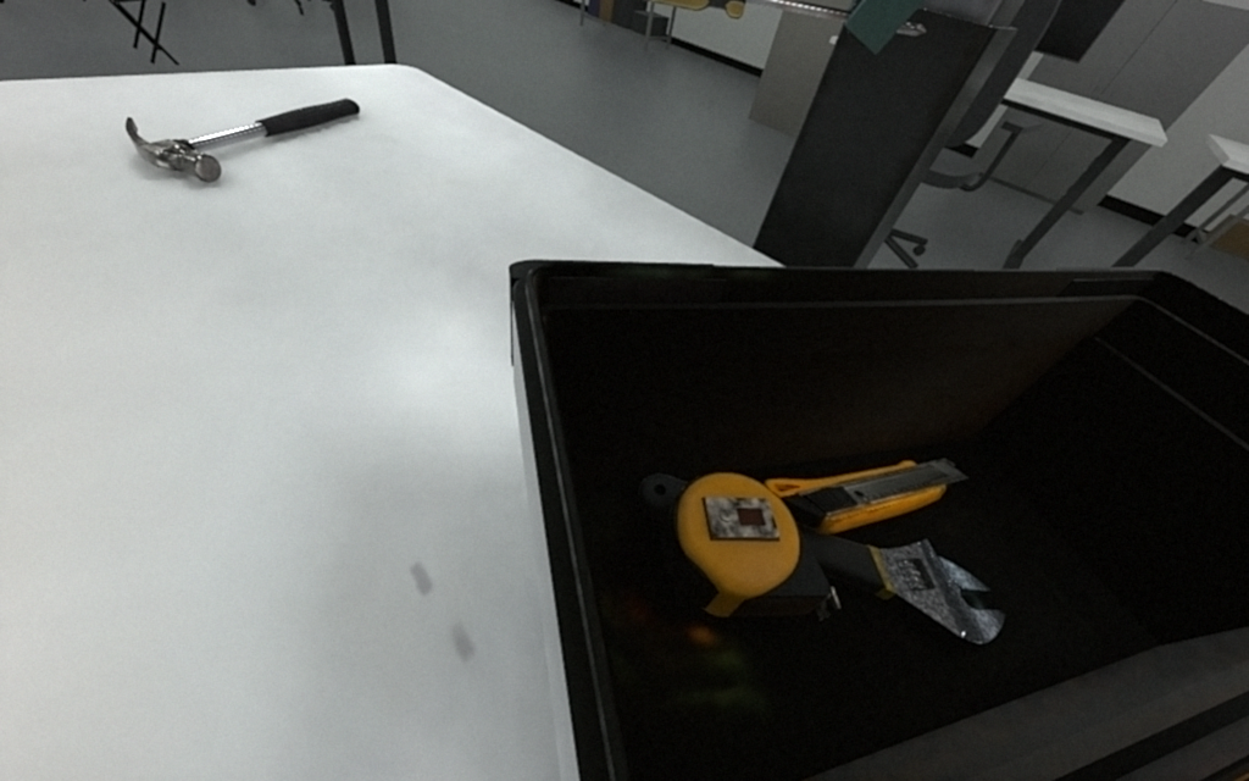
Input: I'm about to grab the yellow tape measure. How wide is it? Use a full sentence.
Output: To fit around the yellow tape measure, the fingers should spread 6.9 centimetres.
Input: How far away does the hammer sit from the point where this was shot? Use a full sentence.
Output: From the viewpoint of this photo, the hammer is 40.7 centimetres away.
